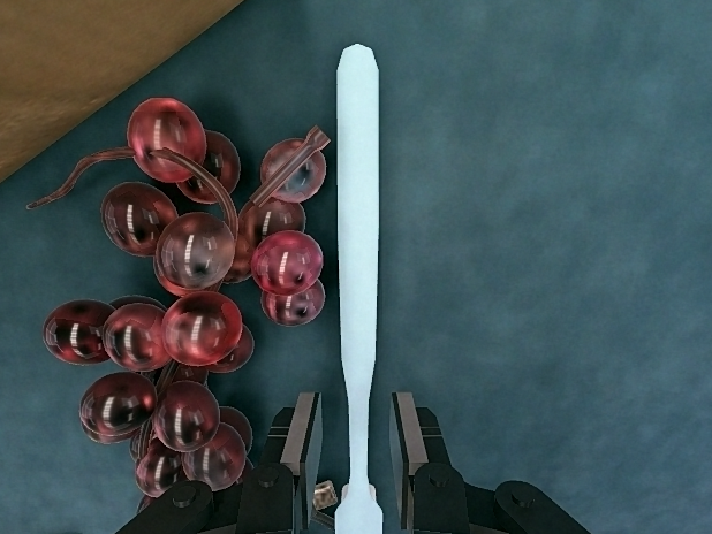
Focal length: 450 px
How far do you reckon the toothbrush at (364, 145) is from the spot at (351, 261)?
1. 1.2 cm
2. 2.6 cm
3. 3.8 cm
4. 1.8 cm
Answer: 3
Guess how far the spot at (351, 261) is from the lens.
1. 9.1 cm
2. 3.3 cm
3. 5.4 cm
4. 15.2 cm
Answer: 4
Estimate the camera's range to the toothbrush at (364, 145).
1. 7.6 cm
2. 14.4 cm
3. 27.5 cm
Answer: 2
